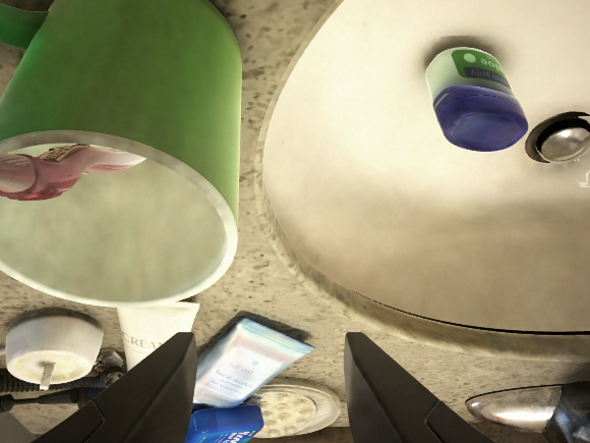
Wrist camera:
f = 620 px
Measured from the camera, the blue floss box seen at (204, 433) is 15.9 inches away.
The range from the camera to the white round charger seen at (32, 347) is 13.8 inches.
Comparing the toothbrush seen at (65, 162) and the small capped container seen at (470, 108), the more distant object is the small capped container.
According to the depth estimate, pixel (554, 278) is 18.7 inches from the camera.
